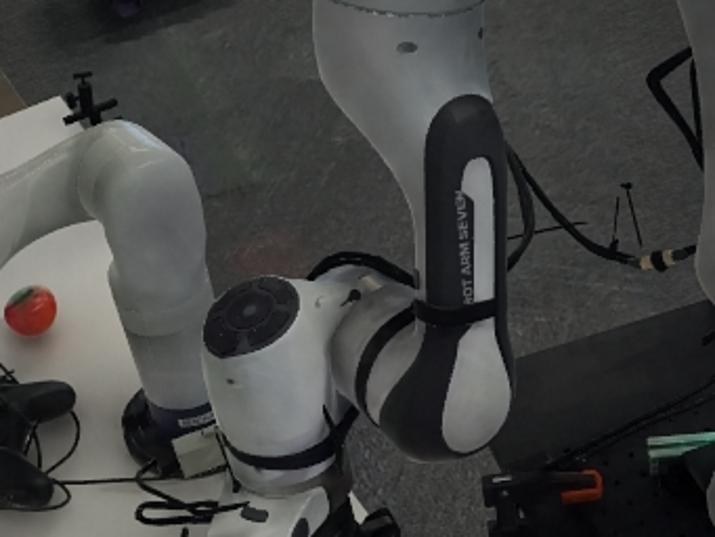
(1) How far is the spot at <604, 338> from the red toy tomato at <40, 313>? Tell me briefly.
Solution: Looks like 0.62 metres.
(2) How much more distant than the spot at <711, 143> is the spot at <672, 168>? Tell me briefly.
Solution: 1.96 metres, approximately.
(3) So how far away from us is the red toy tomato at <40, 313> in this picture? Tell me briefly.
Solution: Somewhere near 1.54 metres.
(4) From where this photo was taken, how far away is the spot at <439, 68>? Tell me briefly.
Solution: Its depth is about 0.86 metres.
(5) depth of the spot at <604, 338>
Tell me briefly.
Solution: Looks like 1.40 metres.
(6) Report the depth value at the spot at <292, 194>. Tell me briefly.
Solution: About 3.00 metres.
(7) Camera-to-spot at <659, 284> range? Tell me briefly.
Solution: I'd say 2.59 metres.
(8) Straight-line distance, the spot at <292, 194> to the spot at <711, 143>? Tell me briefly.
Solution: It comes to 2.13 metres.
